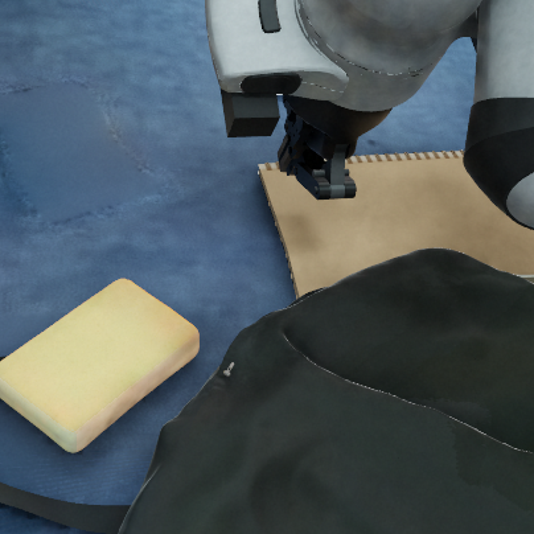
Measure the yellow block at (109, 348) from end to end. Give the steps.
True span ≈ 10.9 cm
Opposite edges: (26, 417), (164, 304)
Span in pixels = sqrt((164 - 26)^2 + (417 - 304)^2) = 178 px
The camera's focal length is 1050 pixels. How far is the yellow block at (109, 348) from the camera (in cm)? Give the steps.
Depth = focal length * true span / span in pixels = 1050 * 10.9 / 178 = 64.3 cm
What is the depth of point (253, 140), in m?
0.843
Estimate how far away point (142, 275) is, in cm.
72.3
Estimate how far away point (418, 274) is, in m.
0.687
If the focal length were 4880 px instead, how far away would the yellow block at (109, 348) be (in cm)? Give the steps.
Depth = focal length * true span / span in pixels = 4880 * 10.9 / 178 = 298.8 cm
